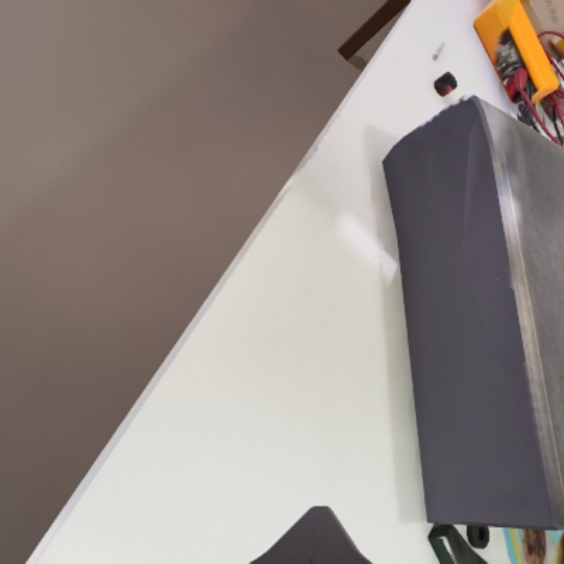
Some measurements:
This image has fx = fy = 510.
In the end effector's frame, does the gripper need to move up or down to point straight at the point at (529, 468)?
Down
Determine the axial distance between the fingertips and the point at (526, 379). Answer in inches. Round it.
6 in
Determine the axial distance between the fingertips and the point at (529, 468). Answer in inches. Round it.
6 in
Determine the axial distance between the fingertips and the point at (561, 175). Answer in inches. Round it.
11 in
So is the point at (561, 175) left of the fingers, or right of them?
Right
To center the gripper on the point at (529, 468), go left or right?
Right
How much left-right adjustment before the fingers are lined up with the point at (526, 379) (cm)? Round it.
Right by 10 cm
